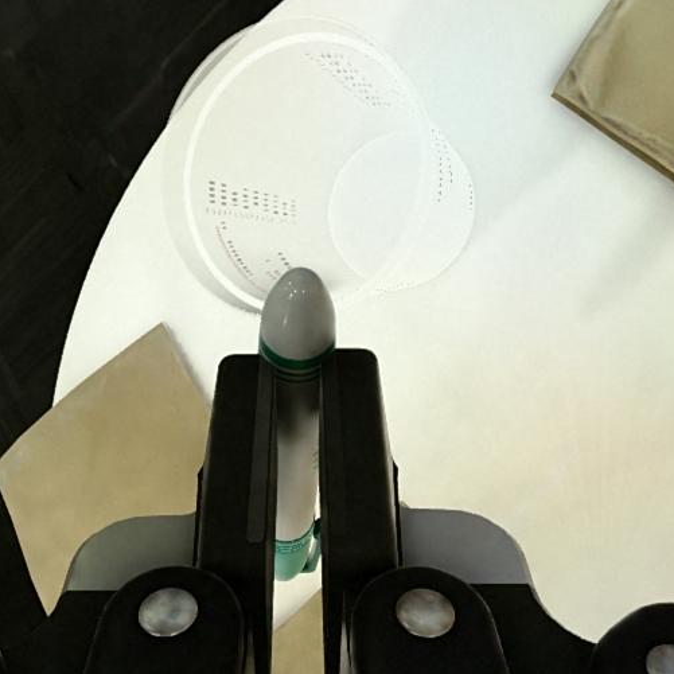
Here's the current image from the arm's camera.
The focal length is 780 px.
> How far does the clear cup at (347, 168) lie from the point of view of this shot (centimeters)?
35.0 cm
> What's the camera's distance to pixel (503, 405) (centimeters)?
32.8 cm
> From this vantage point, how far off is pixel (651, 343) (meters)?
0.304 m
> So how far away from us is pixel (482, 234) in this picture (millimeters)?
329 mm
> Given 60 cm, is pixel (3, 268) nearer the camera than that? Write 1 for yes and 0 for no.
0
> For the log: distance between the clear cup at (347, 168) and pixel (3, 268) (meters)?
1.216 m
